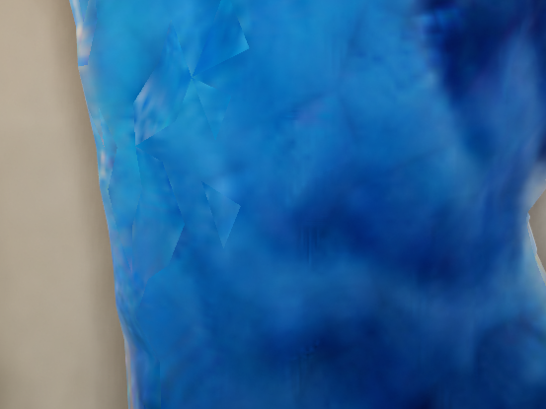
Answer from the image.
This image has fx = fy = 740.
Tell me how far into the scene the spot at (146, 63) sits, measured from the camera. 10.4 centimetres
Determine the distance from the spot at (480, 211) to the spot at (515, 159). 1.2 centimetres
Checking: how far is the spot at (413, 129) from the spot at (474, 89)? 1.0 centimetres
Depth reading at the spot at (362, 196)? 9.8 centimetres
